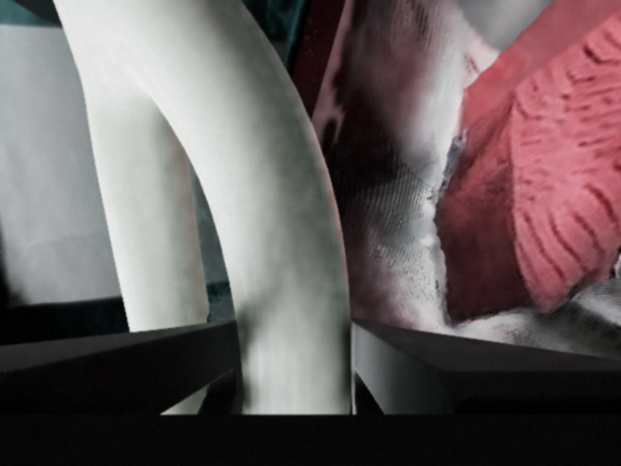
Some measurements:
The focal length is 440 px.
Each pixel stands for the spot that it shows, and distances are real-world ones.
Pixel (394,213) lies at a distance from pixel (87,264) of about 17.5 cm.
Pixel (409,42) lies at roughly 19.3 cm from the camera.
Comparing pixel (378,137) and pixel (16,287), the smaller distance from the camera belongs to pixel (378,137).
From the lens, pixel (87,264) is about 25.5 cm away.
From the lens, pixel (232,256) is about 8.8 cm away.
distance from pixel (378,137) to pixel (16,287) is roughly 27.7 cm
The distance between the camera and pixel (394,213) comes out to 25.7 cm.
